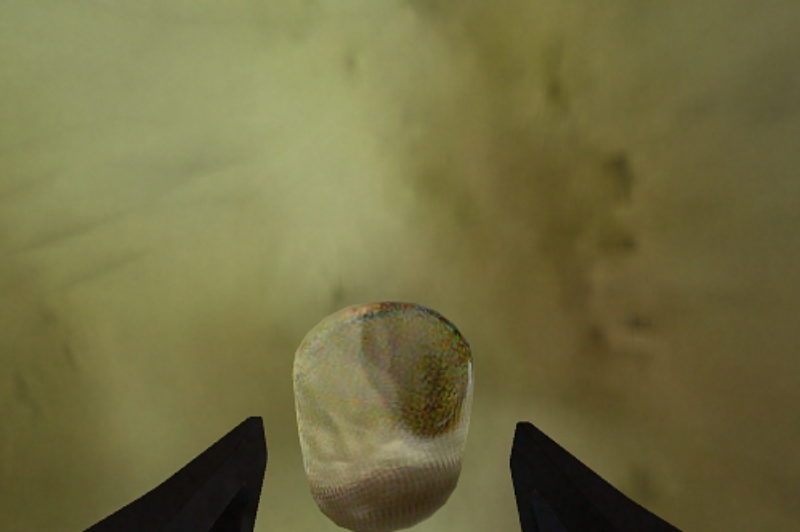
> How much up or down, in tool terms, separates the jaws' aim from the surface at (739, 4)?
9.2 centimetres up
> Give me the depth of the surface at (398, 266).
Around 14.4 centimetres
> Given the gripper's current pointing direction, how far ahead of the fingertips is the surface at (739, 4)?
Around 2.0 centimetres
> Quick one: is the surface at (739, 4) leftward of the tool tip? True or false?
False
